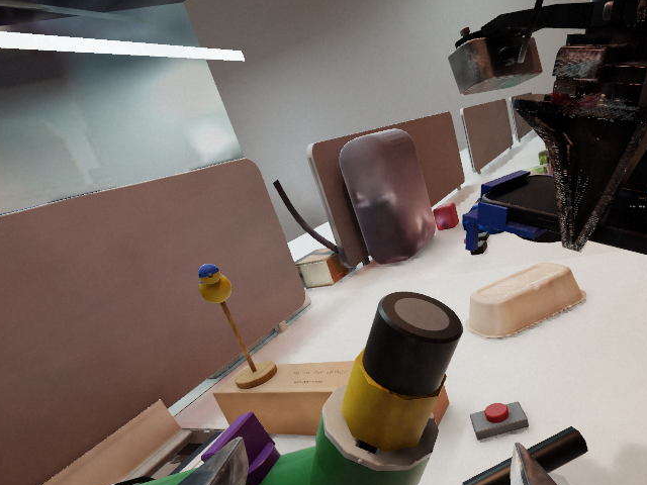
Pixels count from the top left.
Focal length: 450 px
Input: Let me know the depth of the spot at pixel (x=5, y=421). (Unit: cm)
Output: Estimated at 56.4 cm.
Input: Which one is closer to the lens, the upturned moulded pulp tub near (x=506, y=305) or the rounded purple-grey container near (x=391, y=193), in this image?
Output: The upturned moulded pulp tub is the nearer one.
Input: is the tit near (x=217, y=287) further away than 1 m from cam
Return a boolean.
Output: false
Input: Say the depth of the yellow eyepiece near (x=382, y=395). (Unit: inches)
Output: The camera is 5.2 in from the yellow eyepiece near (x=382, y=395).
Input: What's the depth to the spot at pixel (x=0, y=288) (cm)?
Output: That's 59.6 cm.
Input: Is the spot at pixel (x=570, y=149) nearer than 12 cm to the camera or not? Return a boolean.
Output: false
